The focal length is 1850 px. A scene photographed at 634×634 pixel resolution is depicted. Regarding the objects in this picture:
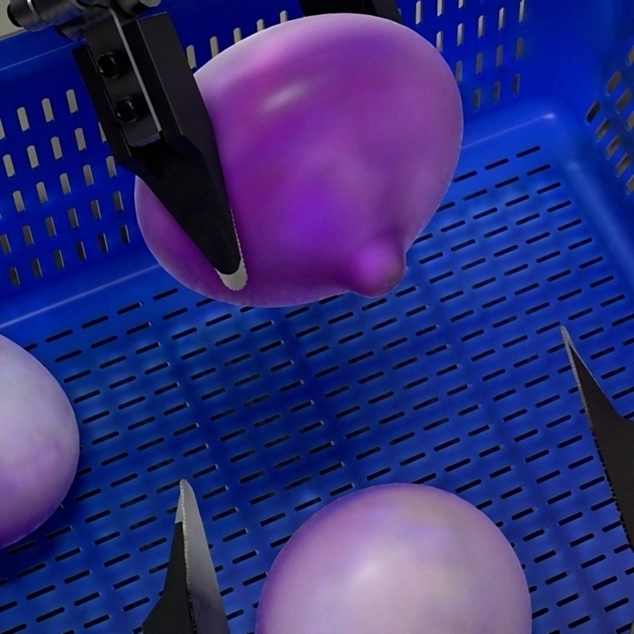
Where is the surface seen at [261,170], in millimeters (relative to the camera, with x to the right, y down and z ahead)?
(-12, -32, 397)

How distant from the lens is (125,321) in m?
0.582

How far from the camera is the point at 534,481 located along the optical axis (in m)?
0.572

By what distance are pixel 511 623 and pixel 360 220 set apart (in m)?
0.150

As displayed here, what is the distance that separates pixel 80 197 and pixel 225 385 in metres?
0.074

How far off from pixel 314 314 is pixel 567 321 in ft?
0.268

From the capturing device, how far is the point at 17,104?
51.4 centimetres

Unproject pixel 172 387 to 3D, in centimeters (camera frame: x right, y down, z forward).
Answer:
(-4.6, 2.2, 58.5)

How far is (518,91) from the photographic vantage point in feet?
2.021

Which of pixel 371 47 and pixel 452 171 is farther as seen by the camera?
pixel 452 171

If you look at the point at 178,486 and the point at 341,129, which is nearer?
the point at 341,129

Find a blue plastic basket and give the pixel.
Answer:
(566,81)

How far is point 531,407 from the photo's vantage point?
0.582 metres

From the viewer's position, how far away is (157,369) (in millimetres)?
587

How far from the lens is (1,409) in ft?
1.666

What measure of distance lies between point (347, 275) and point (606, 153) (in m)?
0.220

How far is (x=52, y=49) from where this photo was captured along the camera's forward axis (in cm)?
50.7

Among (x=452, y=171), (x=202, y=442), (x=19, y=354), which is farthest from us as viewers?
(x=202, y=442)
